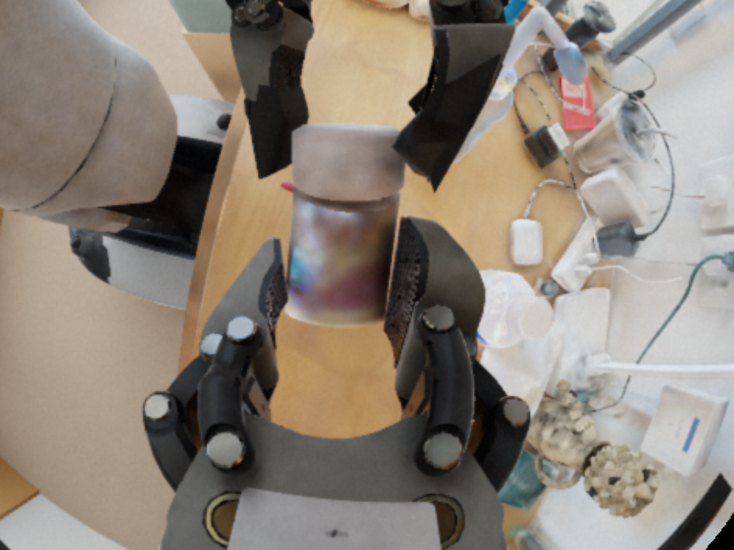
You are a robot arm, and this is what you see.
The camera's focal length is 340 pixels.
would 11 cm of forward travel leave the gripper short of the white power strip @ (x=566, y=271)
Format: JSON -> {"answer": true}
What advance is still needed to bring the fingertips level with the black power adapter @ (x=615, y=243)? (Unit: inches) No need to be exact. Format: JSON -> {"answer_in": 5}
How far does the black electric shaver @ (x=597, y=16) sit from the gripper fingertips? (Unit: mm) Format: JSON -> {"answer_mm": 449}
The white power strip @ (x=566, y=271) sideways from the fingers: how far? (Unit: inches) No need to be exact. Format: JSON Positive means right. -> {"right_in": 12}
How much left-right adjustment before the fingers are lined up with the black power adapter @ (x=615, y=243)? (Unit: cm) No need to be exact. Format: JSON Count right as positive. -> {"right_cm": 35}
